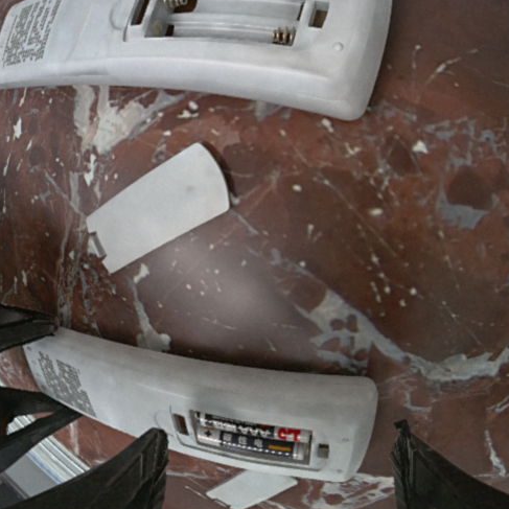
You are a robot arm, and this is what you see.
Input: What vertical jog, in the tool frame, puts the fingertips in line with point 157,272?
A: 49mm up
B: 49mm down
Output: A: 49mm up
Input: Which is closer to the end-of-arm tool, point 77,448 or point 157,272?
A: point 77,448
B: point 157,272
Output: B: point 157,272
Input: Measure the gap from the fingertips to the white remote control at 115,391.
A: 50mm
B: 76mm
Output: B: 76mm
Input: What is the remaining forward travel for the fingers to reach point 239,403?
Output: 14mm
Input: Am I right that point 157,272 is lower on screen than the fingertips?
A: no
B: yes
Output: A: no
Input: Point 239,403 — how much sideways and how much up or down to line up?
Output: 14mm left and 10mm up
